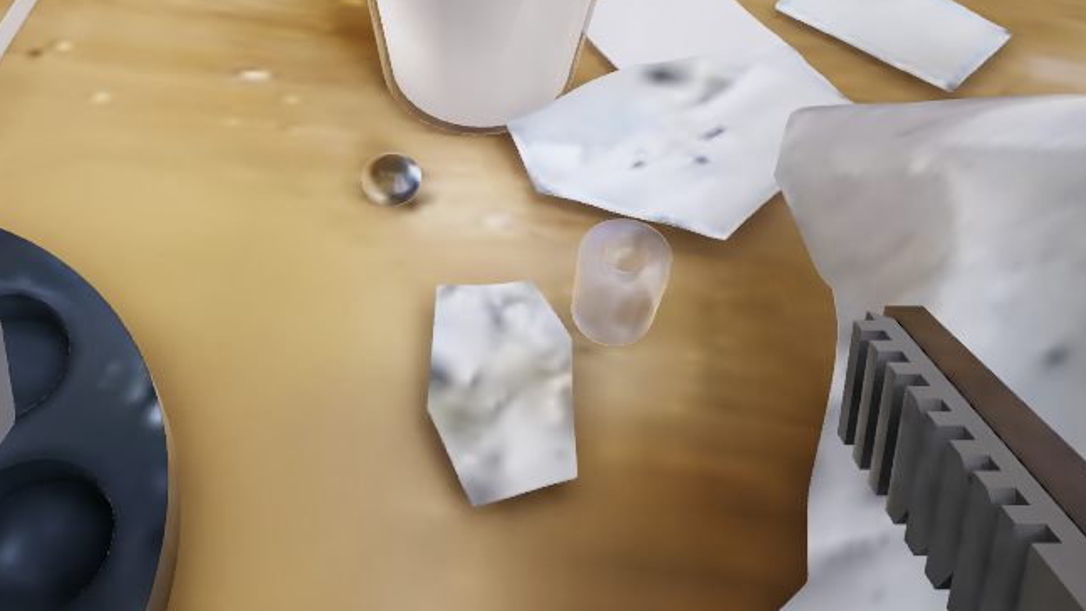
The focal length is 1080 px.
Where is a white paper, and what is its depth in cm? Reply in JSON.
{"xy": [677, 71], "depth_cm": 33.8}
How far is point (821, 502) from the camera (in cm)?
19.9
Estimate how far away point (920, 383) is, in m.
0.090
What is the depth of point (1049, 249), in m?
0.173
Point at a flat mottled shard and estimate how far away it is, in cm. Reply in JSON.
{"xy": [514, 408], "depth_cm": 26.1}
